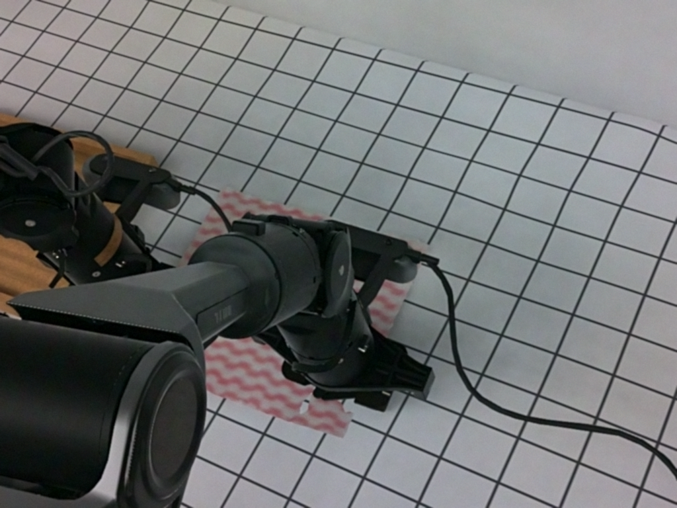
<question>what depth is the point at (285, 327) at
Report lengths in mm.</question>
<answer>654 millimeters</answer>
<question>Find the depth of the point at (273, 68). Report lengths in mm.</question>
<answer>1045 millimeters</answer>
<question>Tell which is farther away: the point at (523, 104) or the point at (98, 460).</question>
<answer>the point at (523, 104)</answer>
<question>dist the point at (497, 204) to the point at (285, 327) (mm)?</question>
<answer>320 millimeters</answer>
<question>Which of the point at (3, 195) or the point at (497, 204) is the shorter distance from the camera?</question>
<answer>the point at (3, 195)</answer>
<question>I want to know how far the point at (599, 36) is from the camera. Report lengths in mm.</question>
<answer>872 millimeters</answer>
